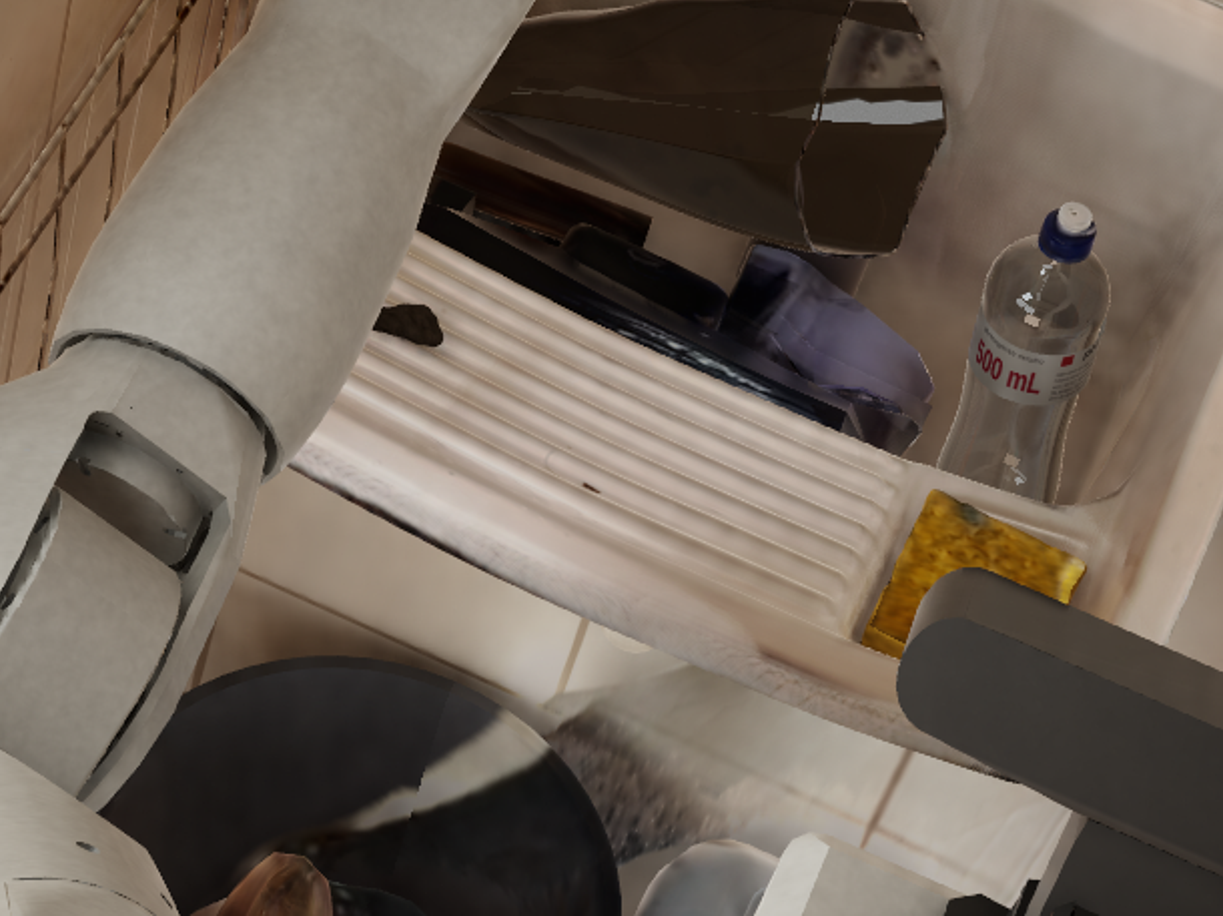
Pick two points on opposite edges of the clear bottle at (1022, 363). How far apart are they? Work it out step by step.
Actual span ≈ 6.0 cm
Edges: (968, 348), (1087, 382)
Span in the image = √((1087 − 968)² + (382 − 348)²) = 124 px
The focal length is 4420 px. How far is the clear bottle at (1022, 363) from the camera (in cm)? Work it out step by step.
Depth = focal length × actual span ÷ span in the image = 4420 × 6.0 ÷ 124 = 213.9 cm
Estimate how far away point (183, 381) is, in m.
1.57
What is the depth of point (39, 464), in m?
1.54
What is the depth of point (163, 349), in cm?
158.3
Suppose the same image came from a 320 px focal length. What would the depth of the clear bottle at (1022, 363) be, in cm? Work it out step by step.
Depth = focal length × actual span ÷ span in the image = 320 × 6.0 ÷ 124 = 15.5 cm
